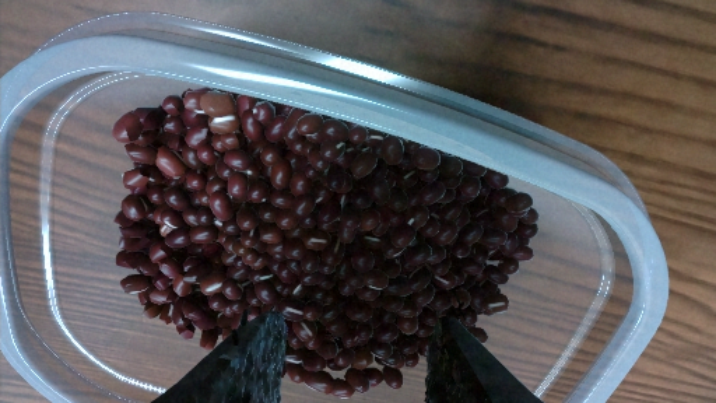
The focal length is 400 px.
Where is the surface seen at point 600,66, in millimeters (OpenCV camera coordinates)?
(85, -48, 142)

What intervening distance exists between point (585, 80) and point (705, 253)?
0.321ft

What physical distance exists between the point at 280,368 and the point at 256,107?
0.065m

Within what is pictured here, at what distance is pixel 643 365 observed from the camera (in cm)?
19.9

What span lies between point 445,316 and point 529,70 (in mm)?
103

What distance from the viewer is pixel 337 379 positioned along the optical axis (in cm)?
13.9

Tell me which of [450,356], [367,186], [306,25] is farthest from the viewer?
[306,25]

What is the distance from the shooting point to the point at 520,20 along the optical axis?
5.38 inches

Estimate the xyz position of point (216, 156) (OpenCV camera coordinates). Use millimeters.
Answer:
(-42, -14, 120)

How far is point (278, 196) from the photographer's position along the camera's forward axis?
0.119 metres

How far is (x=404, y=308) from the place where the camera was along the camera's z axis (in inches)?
5.33

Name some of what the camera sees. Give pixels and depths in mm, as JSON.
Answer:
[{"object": "beans", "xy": [165, 135], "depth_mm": 120}]

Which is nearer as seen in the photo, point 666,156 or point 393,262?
point 393,262

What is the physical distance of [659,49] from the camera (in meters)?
0.139

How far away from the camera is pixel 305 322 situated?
131mm

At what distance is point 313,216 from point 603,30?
0.116 m

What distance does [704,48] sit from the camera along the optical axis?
13.8 centimetres

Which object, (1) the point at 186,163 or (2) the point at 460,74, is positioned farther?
(2) the point at 460,74
